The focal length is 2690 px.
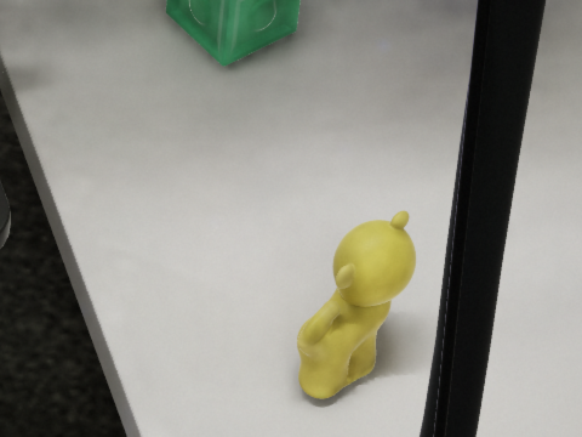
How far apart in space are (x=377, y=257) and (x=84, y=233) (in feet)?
0.58

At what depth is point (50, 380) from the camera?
2163mm

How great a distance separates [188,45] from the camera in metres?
1.52

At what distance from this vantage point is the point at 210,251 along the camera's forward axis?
1417 mm

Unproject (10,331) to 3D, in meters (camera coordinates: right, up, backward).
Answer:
(-0.229, -0.092, -2.194)

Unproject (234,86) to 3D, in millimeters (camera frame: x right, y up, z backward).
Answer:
(-32, 74, -1503)

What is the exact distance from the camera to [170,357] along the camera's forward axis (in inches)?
53.74

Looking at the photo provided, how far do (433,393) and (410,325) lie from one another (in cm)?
33.7

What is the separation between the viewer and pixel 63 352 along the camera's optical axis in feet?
7.17

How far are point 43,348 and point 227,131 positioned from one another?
74.2 centimetres

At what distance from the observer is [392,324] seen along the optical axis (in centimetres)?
139.3

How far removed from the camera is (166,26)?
1.53 metres

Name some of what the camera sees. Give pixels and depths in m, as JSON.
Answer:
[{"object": "yellow toy", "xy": [341, 357], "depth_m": 1.341}]

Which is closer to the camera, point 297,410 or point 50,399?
point 297,410

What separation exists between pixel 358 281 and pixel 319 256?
0.10 metres

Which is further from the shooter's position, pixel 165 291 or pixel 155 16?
pixel 155 16

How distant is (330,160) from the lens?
1470 millimetres

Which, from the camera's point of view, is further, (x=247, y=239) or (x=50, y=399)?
(x=50, y=399)
